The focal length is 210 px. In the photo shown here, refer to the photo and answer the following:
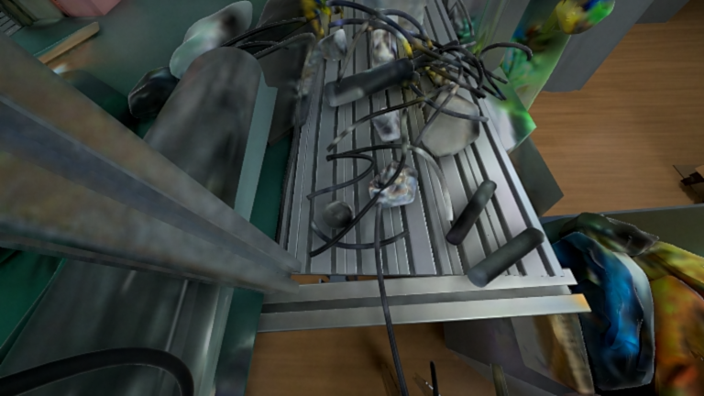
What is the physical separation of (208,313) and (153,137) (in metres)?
0.160

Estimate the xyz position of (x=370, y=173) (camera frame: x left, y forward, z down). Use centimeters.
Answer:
(-2.4, 26.8, -3.0)

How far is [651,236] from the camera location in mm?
359

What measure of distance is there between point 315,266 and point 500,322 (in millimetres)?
549

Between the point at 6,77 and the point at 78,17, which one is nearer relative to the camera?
the point at 6,77

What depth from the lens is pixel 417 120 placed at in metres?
0.308

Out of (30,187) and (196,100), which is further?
(196,100)

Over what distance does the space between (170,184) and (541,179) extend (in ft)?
1.966

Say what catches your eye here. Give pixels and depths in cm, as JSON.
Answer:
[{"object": "dark bar", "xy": [478, 203], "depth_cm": 22.5}, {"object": "tan strip", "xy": [72, 38], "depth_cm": 44.1}, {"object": "dark grey ball", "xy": [335, 216], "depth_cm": 21.3}, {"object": "dark cylinder", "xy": [402, 77], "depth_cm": 32.2}]

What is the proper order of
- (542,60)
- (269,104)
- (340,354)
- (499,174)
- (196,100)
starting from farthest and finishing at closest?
(340,354) → (542,60) → (269,104) → (499,174) → (196,100)

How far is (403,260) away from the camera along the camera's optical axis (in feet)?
0.712

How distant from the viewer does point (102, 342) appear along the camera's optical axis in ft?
0.360

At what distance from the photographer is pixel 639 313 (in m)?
0.305

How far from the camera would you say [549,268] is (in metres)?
0.210

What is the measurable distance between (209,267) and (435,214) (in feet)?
0.707

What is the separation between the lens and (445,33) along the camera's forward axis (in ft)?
1.350

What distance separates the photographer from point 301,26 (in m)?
0.424

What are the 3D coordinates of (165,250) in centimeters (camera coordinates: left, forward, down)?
(5.8, 6.7, 1.7)
